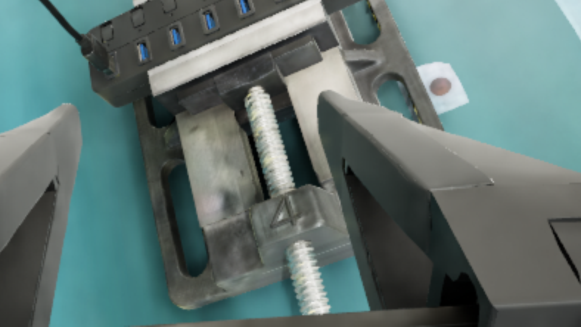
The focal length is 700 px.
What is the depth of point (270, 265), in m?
0.336
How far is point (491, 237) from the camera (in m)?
0.088
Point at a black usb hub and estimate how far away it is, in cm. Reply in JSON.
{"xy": [137, 46], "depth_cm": 39.2}
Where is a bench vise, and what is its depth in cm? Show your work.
Pixel: (248, 62)
Edges: (225, 36), (330, 263)
Span in pixels = sqrt((330 - 225)**2 + (263 - 36)**2) = 250 px
True span ~ 12.8 cm
Depth = focal length * true span / span in pixels = 700 * 12.8 / 250 = 35.8 cm
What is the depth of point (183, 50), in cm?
37.7
